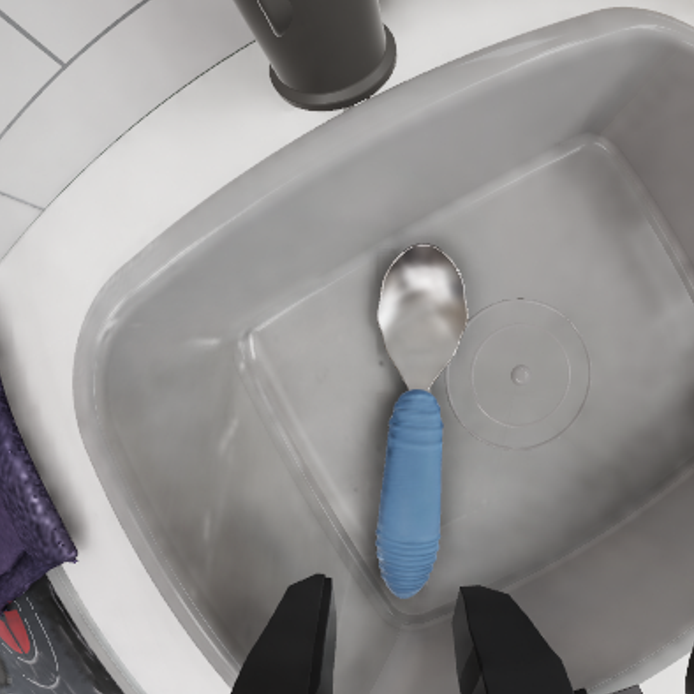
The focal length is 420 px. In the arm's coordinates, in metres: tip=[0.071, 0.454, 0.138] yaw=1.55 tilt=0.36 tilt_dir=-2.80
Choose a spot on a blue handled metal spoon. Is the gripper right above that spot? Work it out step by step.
Blue handled metal spoon: at (420, 273)
Going straight down, the gripper lands at: (410, 541)
Offset right in the picture ~ 0.003 m
Offset up in the picture ~ 0.097 m
Picture right, in the arm's axes = (cos(yaw), sin(yaw)) = (cos(1.55), sin(1.55)) = (0.021, 1.000)
Picture up, in the arm's axes = (-sin(yaw), cos(yaw)) = (-1.000, 0.021)
Move = offset right * picture right + offset up * picture up = 0.003 * (0.021, 1.000) + 0.097 * (-1.000, 0.021) = (-0.097, 0.005) m
Goal = tip + move = (0.071, 0.454) + (-0.097, 0.005) = (-0.026, 0.459) m
Distance to move = sqrt((-0.097)**2 + 0.005**2) = 0.097 m
Lined up (within 0.02 m)? 0.097 >= 0.02, so no
